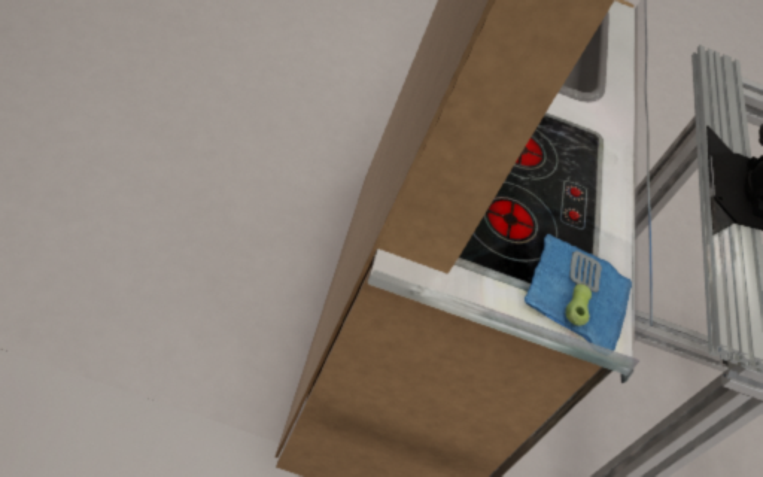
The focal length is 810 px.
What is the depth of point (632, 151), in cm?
100.0
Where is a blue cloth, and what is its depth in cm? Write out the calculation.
Pixel: (607, 318)
Edges: (534, 271), (625, 314)
Apparent span = √((625 − 534)² + (314 − 271)²) = 101 px
Physical span ≈ 10.6 cm
Depth = focal length × physical span ÷ apparent span = 810 × 10.6 ÷ 101 = 85.0 cm
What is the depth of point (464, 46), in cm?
62.1
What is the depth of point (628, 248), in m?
0.895
